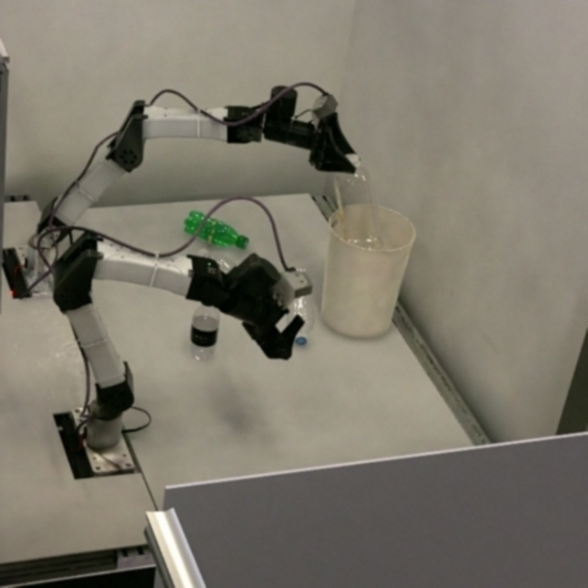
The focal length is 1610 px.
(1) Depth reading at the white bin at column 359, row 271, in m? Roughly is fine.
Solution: 3.5 metres, roughly.
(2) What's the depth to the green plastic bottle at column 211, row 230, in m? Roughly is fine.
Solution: Close to 3.8 metres.
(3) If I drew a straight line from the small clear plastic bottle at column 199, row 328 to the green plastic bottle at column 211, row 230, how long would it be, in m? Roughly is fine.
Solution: roughly 0.5 metres
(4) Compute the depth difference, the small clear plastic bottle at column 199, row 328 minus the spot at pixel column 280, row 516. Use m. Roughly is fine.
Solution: 1.7 metres behind.
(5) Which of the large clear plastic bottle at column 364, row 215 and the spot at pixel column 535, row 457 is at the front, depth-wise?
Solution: The spot at pixel column 535, row 457 is closer.
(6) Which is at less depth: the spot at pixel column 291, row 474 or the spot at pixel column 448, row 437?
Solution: The spot at pixel column 291, row 474, it seems.
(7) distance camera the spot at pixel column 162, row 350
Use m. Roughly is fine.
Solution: Estimated at 3.5 metres.
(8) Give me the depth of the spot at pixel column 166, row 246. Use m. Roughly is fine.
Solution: About 3.8 metres from the camera.
